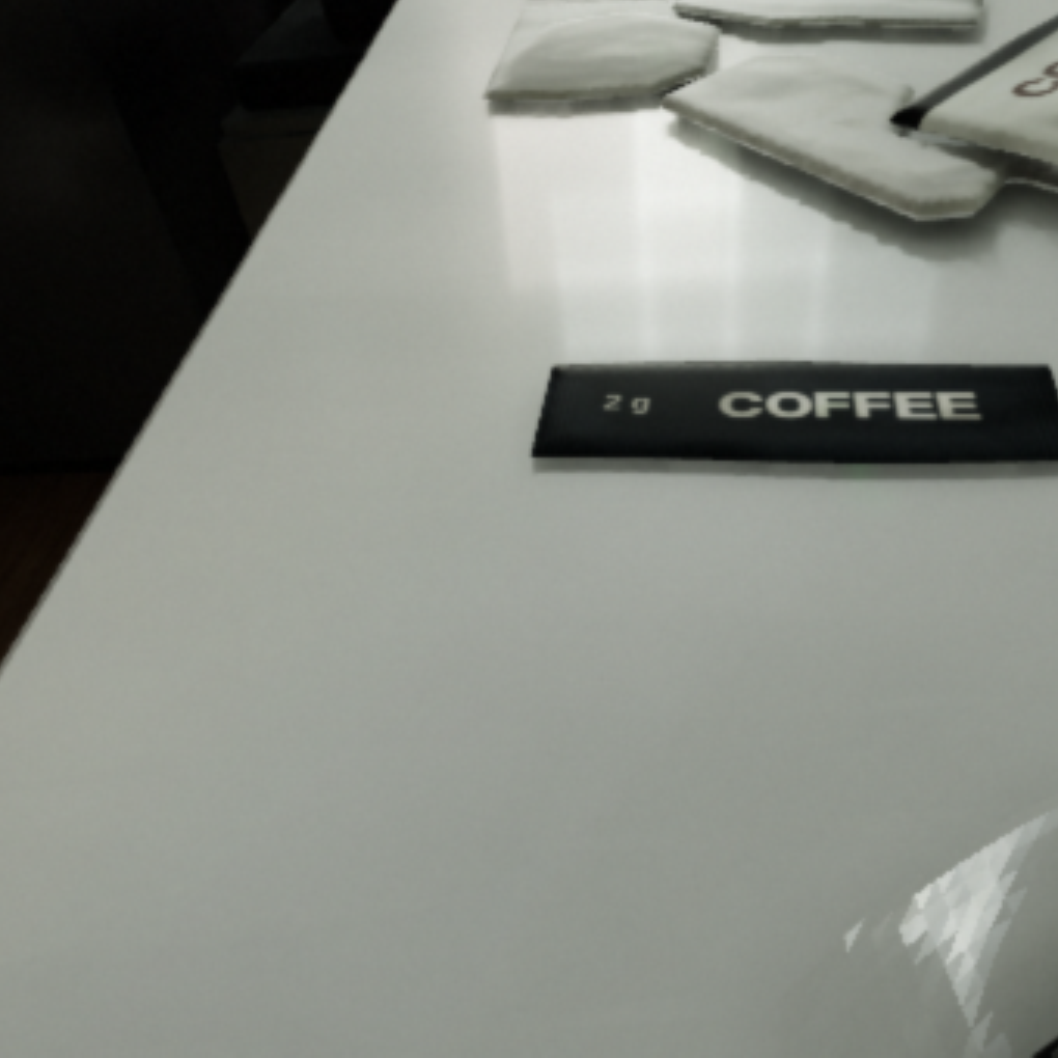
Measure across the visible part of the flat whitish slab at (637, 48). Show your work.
Real size ~ 9.2 cm
Edges: (501, 56), (715, 44)
Apparent size = sqrt((715 - 501)**2 + (56 - 44)**2) = 214 px
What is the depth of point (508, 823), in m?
0.138
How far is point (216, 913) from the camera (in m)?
0.133
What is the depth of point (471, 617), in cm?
16.8
